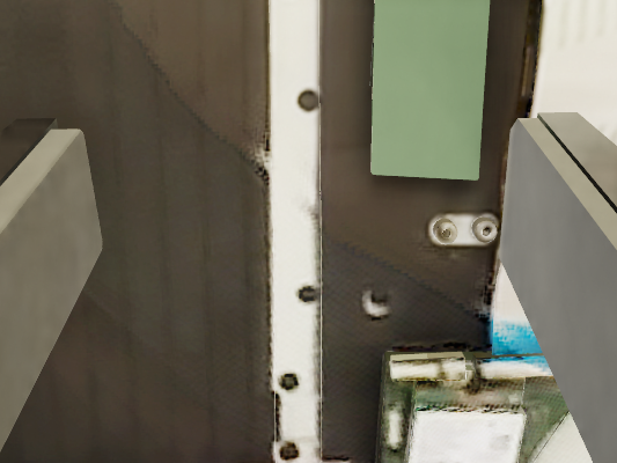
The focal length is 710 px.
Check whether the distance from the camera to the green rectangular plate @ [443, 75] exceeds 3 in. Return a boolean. True
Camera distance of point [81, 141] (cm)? Point [81, 141] appears at a camera distance of 7.2 cm.
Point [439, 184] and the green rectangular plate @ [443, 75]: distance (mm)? The green rectangular plate @ [443, 75] lies at a distance from point [439, 184] of about 20 mm.
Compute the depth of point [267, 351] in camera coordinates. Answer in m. The distance between the lens and point [267, 351] is 0.143 m.
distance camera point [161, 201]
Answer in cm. Point [161, 201] has a depth from the camera of 13.5 cm.
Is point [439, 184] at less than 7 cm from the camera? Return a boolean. False
